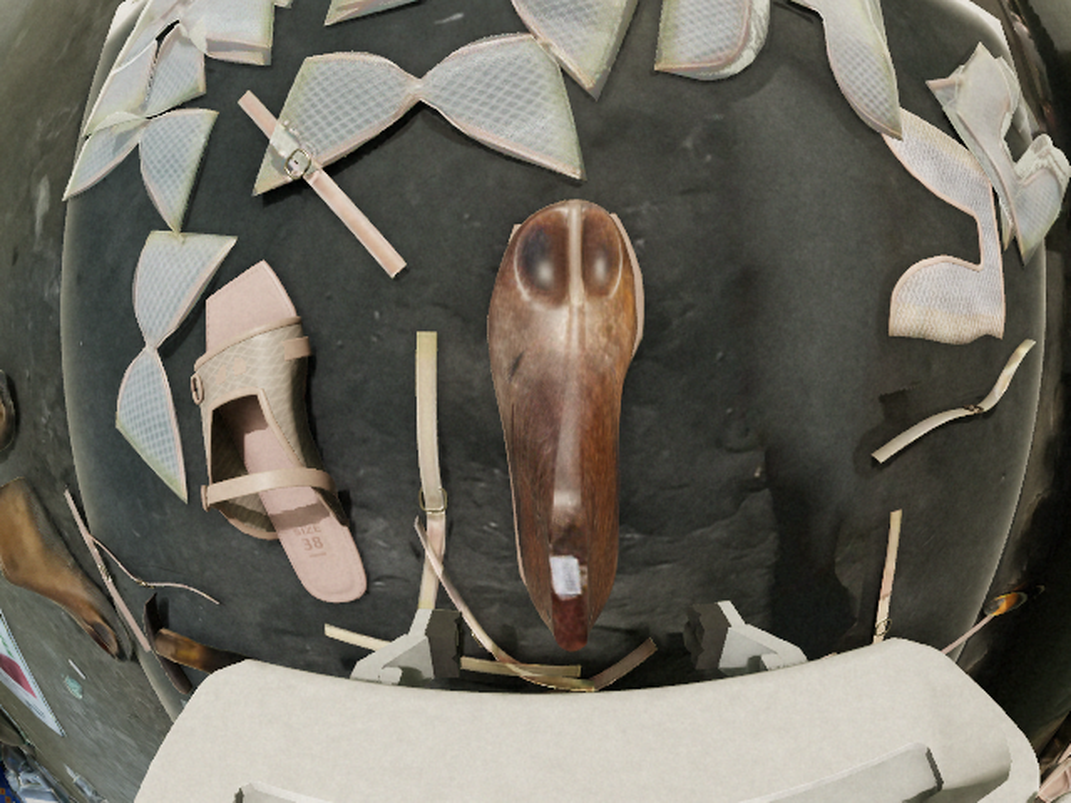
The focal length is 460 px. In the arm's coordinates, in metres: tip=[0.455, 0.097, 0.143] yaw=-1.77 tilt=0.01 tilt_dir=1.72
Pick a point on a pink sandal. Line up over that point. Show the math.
Pink sandal: pixel (288, 494)
Where the gripper would land: (567, 544)
Error right in the image ≈ -0.189 m
Error up in the image ≈ -0.018 m (as if seen from straight overhead; perspective puts the point's pixel above the landing spot)
Image right, in the arm's axes = (cos(yaw), sin(yaw)) = (cos(-1.77), sin(-1.77)) = (-0.198, -0.980)
Image up, in the arm's axes = (-sin(yaw), cos(yaw)) = (0.980, -0.198)
Move = error right * image right + error up * image up = -0.189 * (-0.198, -0.980) + (-0.018) * (0.980, -0.198) = (0.020, 0.189) m
Goal = tip + move = (0.455, 0.097) + (0.020, 0.189) = (0.475, 0.286) m
Length of the move = sqrt(0.020^2 + 0.189^2) = 0.190 m
Lined up before the move (within 0.02 m)? 0.190 >= 0.02, so no
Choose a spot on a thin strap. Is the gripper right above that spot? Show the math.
Thin strap: pixel (425, 541)
Where the gripper would land: (567, 544)
Error right in the image ≈ -0.088 m
Error up in the image ≈ -0.044 m
Image right, in the arm's axes = (cos(yaw), sin(yaw)) = (cos(-1.77), sin(-1.77)) = (-0.198, -0.980)
Image up, in the arm's axes = (-sin(yaw), cos(yaw)) = (0.980, -0.198)
Move = error right * image right + error up * image up = -0.088 * (-0.198, -0.980) + (-0.044) * (0.980, -0.198) = (-0.026, 0.095) m
Goal = tip + move = (0.455, 0.097) + (-0.026, 0.095) = (0.429, 0.192) m
Length of the move = sqrt((-0.026)^2 + 0.095^2) = 0.098 m
Lined up (within 0.02 m)? 0.098 >= 0.02, so no
